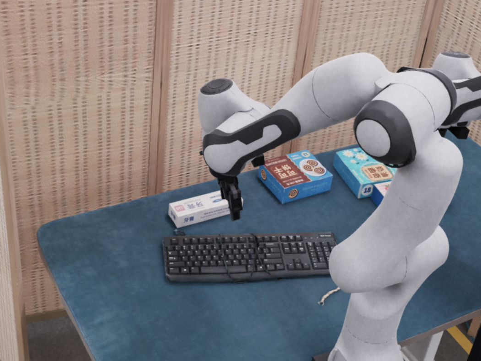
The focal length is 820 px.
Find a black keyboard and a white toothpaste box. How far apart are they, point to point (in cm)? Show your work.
Black keyboard: pixel (186, 250), depth ~ 202.1 cm
White toothpaste box: pixel (206, 203), depth ~ 214.8 cm
Offset in the image plane ~ 11.7 cm
Depth offset = 214.8 - 202.1 = 12.7 cm
Straight-line distance = sqrt(offset in the image plane**2 + depth offset**2) = sqrt(11.7**2 + 12.7**2) = 17.3 cm
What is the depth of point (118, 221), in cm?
210.7
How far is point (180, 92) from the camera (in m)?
2.41
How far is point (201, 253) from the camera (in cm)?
202.0
